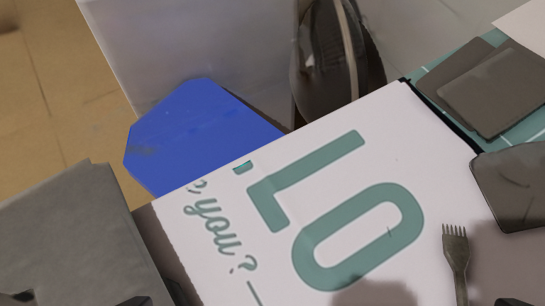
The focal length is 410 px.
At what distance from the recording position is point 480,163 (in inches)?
12.03

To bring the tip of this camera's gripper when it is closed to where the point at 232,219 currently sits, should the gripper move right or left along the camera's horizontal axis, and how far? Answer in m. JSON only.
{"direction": "left", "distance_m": 0.041}

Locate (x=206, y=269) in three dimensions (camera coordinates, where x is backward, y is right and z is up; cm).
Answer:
(-27.0, -4.4, -7.8)

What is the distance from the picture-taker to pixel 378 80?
894 mm

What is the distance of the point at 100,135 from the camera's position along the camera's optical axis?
4.065ft

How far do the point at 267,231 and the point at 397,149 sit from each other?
0.12 metres

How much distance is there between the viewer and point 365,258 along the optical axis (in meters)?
0.27

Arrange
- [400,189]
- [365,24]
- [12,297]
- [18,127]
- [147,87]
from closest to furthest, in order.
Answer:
[12,297] → [400,189] → [147,87] → [365,24] → [18,127]

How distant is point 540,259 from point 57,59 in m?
1.53

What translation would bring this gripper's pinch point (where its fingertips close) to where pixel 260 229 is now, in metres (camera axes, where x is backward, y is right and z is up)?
(-0.180, -0.021, -0.012)

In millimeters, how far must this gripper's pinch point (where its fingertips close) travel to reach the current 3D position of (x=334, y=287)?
167

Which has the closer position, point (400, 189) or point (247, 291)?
point (247, 291)

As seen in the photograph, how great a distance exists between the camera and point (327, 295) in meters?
0.26

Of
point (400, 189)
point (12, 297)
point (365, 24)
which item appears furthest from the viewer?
point (365, 24)

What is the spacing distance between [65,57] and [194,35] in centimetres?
96.3

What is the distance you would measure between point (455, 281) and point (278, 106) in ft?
2.23

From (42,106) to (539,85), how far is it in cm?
136.6

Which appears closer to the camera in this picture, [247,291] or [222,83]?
[247,291]

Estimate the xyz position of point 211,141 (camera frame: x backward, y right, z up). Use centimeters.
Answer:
(-66.6, -10.1, 1.9)

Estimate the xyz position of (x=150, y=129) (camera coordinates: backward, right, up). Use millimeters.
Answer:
(-681, -205, 39)

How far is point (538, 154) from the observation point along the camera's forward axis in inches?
12.16

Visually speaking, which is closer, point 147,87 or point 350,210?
point 350,210

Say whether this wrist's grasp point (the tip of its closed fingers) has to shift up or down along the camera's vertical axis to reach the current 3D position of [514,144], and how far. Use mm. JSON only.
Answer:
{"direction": "up", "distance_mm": 49}

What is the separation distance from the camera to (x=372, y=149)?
0.32m

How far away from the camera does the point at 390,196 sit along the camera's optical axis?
0.30 m

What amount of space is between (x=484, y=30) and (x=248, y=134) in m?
0.39

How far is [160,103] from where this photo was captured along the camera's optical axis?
0.71m
